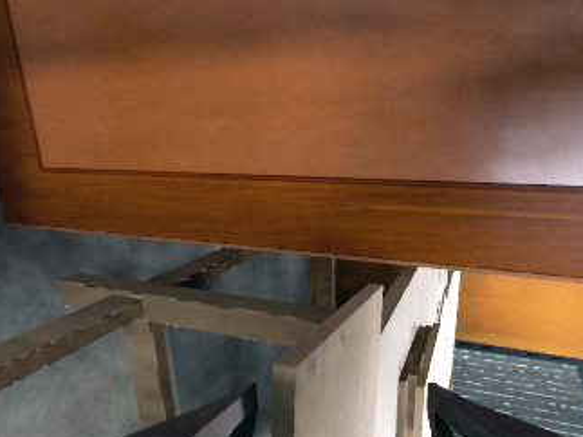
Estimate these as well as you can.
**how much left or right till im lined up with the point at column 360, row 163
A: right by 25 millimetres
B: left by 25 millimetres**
A

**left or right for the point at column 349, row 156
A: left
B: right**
B

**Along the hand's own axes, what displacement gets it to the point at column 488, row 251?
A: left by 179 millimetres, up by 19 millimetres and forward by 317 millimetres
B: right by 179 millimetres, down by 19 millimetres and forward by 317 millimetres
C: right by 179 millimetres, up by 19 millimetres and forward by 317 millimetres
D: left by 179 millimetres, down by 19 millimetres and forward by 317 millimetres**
B

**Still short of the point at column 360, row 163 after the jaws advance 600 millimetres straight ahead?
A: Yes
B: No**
B

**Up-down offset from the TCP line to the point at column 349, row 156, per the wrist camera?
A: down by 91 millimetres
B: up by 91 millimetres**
B

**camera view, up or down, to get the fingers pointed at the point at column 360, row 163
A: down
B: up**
B

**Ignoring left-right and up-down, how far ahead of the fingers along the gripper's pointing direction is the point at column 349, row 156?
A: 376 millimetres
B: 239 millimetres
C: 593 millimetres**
A

